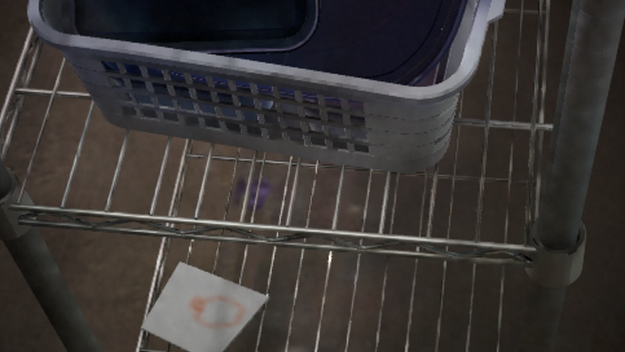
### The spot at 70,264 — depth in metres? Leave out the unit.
1.58

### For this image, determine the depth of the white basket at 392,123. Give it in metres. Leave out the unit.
0.74

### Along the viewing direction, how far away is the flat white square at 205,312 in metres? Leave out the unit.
1.24

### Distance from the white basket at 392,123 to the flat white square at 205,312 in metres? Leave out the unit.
0.55

